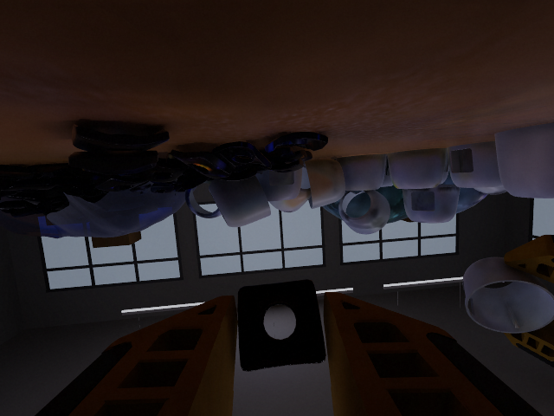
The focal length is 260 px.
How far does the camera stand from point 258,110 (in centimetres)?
8.3

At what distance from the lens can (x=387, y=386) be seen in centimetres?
4.7

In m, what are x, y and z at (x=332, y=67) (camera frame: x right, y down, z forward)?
(0.011, -0.028, 0.053)

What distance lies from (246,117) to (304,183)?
0.302m

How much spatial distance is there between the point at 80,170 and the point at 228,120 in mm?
154

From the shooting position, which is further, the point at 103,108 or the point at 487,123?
the point at 487,123

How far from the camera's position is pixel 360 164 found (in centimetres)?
34.1

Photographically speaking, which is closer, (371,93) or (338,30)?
(338,30)

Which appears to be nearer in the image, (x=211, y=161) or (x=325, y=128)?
(x=325, y=128)

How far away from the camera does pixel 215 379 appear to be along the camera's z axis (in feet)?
0.203

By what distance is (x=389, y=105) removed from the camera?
0.088m

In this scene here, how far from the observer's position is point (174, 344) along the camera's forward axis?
0.235 ft

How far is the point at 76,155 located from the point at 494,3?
107 mm

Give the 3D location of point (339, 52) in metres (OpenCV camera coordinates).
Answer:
(0.011, -0.028, 0.047)

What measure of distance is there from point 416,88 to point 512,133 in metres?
0.158

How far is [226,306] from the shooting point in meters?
0.080

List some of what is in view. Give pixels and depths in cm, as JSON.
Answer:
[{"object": "hollow housing", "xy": [517, 315], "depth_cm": 26.5}]

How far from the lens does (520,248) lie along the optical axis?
0.249 m
